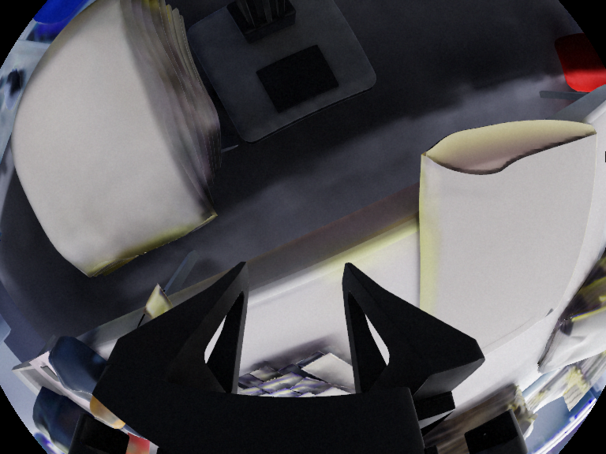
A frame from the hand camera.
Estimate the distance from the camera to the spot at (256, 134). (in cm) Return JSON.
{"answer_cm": 66}
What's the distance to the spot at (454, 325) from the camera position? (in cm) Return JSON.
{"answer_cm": 23}
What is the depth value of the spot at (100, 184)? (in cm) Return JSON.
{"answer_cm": 24}
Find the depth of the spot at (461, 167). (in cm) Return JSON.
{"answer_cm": 16}
